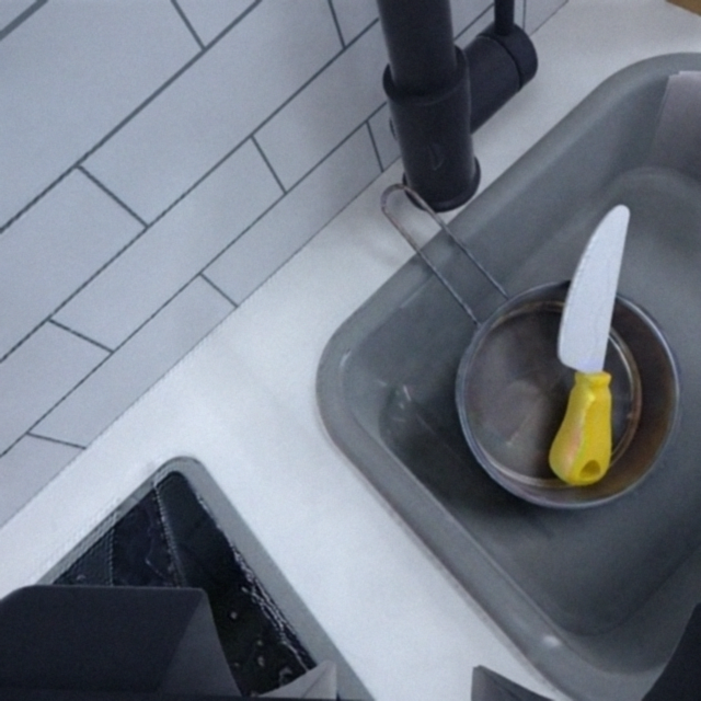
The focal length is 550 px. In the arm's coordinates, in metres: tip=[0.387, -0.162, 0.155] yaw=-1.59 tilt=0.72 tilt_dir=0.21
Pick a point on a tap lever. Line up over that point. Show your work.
Tap lever: at (497, 29)
Spot straight below the gripper: (429, 644)
Offset right in the image: about 0.041 m
Offset up in the image: about 0.225 m
Image right, in the arm's axes = (cos(yaw), sin(yaw)) = (cos(-1.59), sin(-1.59)) = (-0.019, -1.000)
Image up, in the arm's axes = (-sin(yaw), cos(yaw)) = (1.000, -0.019)
Move = offset right * image right + offset up * image up = 0.041 * (-0.019, -1.000) + 0.225 * (1.000, -0.019) = (0.224, -0.045) m
Goal = tip + move = (0.387, -0.162) + (0.224, -0.045) = (0.611, -0.207) m
Length of the move = sqrt(0.224^2 + (-0.045)^2) = 0.228 m
Already lined up (within 0.02 m)? 0.228 >= 0.02, so no
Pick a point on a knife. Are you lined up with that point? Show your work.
Knife: at (578, 324)
Spot straight below the gripper: (429, 644)
Offset right in the image: about 0.068 m
Offset up in the image: about 0.124 m
Image right, in the arm's axes = (cos(yaw), sin(yaw)) = (cos(-1.59), sin(-1.59)) = (-0.019, -1.000)
Image up, in the arm's axes = (-sin(yaw), cos(yaw)) = (1.000, -0.019)
Move = offset right * image right + offset up * image up = 0.068 * (-0.019, -1.000) + 0.124 * (1.000, -0.019) = (0.123, -0.070) m
Goal = tip + move = (0.387, -0.162) + (0.123, -0.070) = (0.510, -0.232) m
Length of the move = sqrt(0.123^2 + (-0.070)^2) = 0.142 m
Lined up (within 0.02 m)? 0.142 >= 0.02, so no
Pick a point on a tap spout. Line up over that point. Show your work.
Tap spout: at (405, 36)
Spot straight below the gripper: (429, 644)
Offset right in the image: about 0.009 m, after correcting for the viewing angle (in raw pixels, the point is left of the landing spot)
Offset up in the image: about 0.188 m
Image right, in the arm's axes = (cos(yaw), sin(yaw)) = (cos(-1.59), sin(-1.59)) = (-0.019, -1.000)
Image up, in the arm's axes = (-sin(yaw), cos(yaw)) = (1.000, -0.019)
Move = offset right * image right + offset up * image up = 0.009 * (-0.019, -1.000) + 0.188 * (1.000, -0.019) = (0.188, -0.013) m
Goal = tip + move = (0.387, -0.162) + (0.188, -0.013) = (0.575, -0.175) m
Length of the move = sqrt(0.188^2 + (-0.013)^2) = 0.188 m
Already lined up (within 0.02 m)? 0.188 >= 0.02, so no
